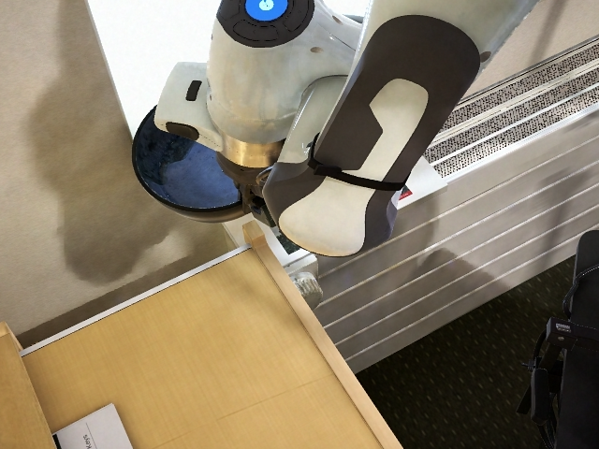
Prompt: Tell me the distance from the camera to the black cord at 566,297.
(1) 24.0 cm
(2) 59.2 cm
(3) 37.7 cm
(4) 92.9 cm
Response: (4) 92.9 cm

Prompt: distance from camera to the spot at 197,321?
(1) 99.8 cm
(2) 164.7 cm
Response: (1) 99.8 cm

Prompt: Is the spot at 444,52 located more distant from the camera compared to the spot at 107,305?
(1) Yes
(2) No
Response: (2) No

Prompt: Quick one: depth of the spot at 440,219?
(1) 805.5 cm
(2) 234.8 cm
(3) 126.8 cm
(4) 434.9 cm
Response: (3) 126.8 cm

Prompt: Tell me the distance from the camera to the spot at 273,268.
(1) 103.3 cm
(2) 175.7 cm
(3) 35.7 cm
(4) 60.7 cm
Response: (1) 103.3 cm

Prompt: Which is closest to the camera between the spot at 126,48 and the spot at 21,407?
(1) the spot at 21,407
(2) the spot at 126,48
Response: (1) the spot at 21,407

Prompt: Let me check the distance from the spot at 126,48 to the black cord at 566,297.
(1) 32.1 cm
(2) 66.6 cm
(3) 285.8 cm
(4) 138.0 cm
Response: (2) 66.6 cm

